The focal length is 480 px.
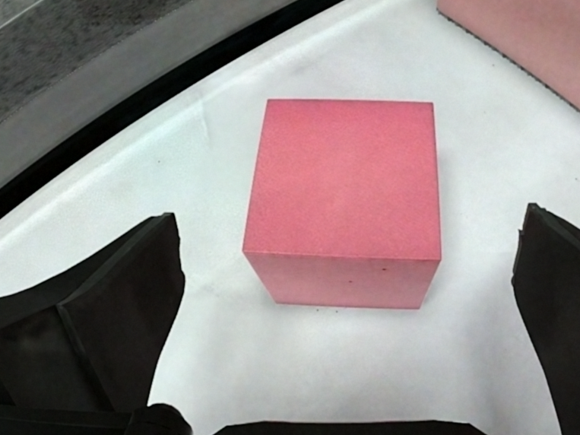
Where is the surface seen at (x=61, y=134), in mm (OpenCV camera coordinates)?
(-125, -43, 239)

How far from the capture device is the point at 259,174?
156 millimetres

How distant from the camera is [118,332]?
9.3 cm

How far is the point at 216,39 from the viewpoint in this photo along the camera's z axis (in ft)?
0.845

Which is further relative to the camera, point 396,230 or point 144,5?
point 144,5

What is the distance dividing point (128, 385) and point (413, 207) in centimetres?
9.5

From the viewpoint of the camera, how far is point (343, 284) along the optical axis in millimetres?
164

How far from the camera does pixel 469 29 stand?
248 millimetres

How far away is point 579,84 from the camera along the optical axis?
0.671 feet

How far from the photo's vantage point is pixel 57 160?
267 millimetres

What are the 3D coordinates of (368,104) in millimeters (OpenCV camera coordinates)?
(27, -39, 163)

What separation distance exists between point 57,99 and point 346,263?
0.566 ft

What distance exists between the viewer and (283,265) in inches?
6.00

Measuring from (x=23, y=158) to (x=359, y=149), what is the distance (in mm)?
185
